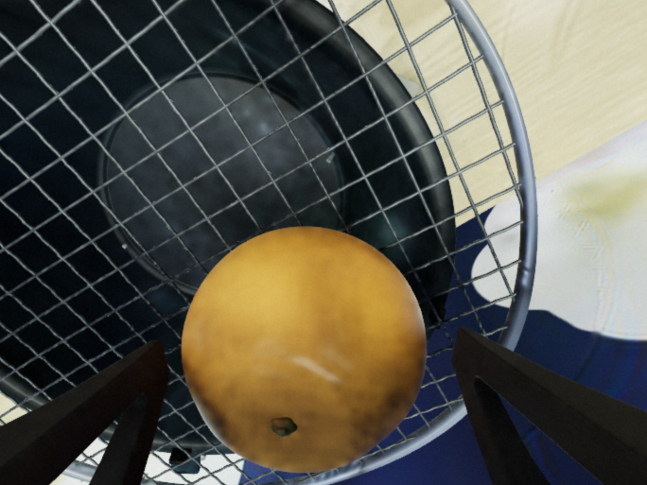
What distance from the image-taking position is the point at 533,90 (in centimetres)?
28.1

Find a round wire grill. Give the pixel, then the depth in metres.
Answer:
[523,166], 0.116 metres

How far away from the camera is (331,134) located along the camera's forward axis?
213 mm

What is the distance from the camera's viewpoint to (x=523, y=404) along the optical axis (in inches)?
3.18

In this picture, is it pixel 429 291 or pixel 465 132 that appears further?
pixel 465 132

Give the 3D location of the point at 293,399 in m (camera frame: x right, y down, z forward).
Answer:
(-0.007, 0.037, 0.088)

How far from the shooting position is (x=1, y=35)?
10.3 cm

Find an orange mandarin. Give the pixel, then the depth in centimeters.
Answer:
(259, 349), 8.5 centimeters

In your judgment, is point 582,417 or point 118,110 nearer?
point 582,417

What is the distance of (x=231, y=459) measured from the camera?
33.1 cm

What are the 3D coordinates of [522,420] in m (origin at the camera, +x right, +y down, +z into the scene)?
(0.107, 0.096, 0.199)

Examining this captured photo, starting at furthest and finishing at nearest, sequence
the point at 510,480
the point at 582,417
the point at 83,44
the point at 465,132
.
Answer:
the point at 465,132 > the point at 83,44 > the point at 510,480 > the point at 582,417

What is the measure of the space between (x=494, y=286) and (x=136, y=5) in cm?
26.9

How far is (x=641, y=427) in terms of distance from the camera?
60 mm

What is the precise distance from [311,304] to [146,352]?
0.049m

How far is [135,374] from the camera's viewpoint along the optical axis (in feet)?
0.304

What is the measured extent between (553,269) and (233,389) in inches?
9.52

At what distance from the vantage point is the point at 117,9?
13.0 centimetres

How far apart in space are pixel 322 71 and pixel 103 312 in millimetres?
189
